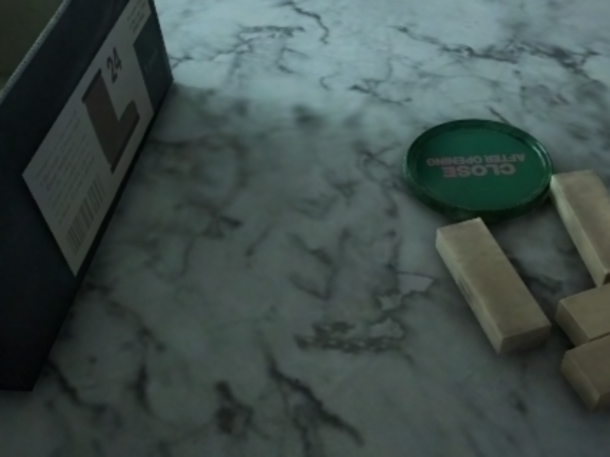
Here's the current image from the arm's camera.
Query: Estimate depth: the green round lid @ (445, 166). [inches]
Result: Approximately 16.5 in.
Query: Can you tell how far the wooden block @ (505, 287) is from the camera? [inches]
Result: Approximately 13.3 in.
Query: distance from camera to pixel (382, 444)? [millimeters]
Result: Approximately 302 mm.
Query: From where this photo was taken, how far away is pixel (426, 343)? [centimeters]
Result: Approximately 33.7 cm.
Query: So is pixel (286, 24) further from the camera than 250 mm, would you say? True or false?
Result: True.
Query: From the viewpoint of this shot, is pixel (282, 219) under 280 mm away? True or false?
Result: False.
